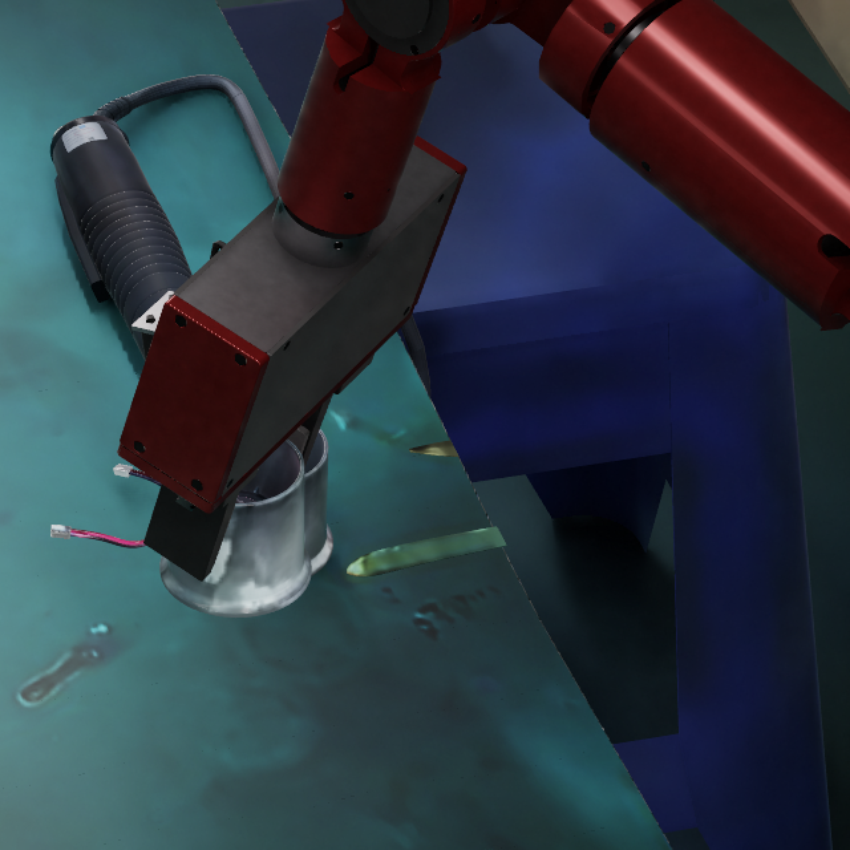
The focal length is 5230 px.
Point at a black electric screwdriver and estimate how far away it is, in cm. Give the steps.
Location: (118, 260)
Endpoints: (77, 253), (165, 213)
Span in pixels = √((165 − 77)² + (253 − 213)²) = 97 px
Physical span ≈ 4.4 cm
Depth = focal length × physical span / span in pixels = 5230 × 4.4 / 97 = 237.2 cm
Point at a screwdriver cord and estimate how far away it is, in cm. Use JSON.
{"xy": [141, 96], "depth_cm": 247.6}
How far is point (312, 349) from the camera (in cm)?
194.5
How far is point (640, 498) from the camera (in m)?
3.36
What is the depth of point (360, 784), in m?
2.12
